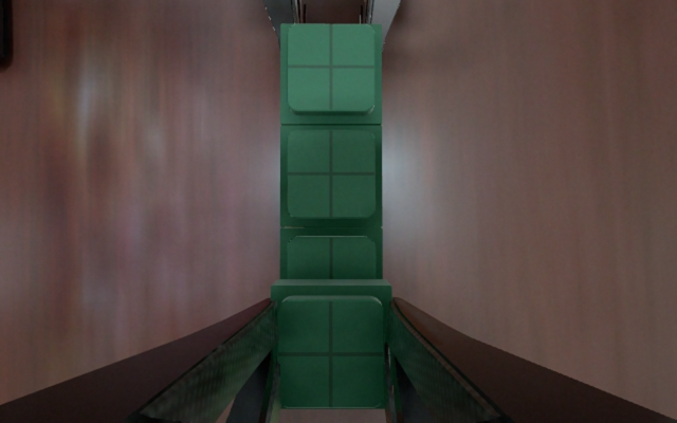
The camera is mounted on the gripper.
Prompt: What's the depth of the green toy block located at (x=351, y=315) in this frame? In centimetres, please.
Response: Around 8.2 cm

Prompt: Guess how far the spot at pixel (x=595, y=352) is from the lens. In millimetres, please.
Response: Around 213 mm

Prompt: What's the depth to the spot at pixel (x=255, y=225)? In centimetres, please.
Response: Around 21.6 cm

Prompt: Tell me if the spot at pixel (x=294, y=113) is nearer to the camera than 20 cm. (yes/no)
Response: Yes

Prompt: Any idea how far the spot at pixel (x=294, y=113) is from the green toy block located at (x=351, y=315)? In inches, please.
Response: Around 2.4 in

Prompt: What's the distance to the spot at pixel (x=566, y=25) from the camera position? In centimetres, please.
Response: Around 22.0 cm

